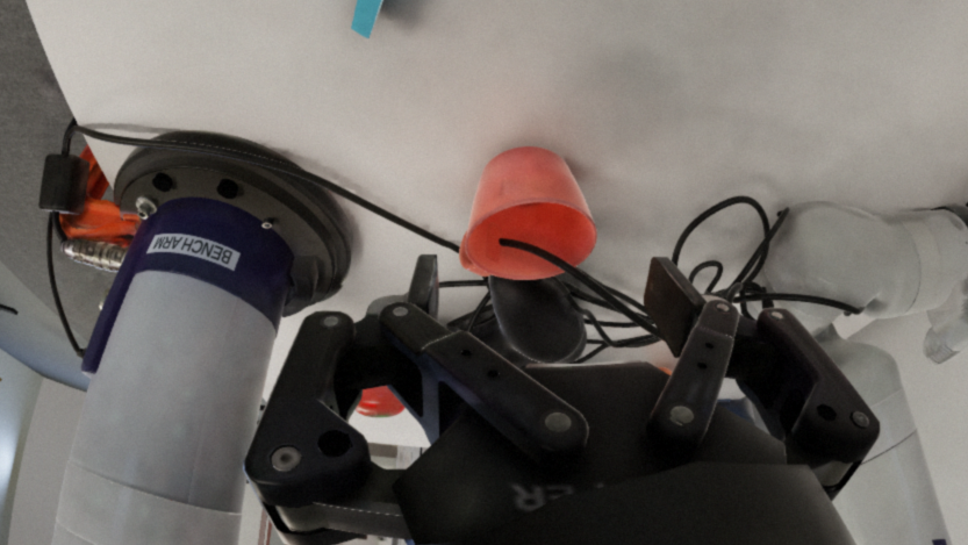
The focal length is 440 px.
Sideways distance, fingertips to point [654, 186] (mm)? 69 millimetres right
quick check: point [714, 143] left or right of the tool tip right
Q: lateral offset of point [877, 113] from the end effector's fingertips. Answer in mm. 193 millimetres right
Using the camera on my hand, how far up or down is point [714, 143] from where I point (mm)? 49 millimetres up
Would the gripper still be short of point [714, 143] after advancing 90 millimetres in the direction it points? no
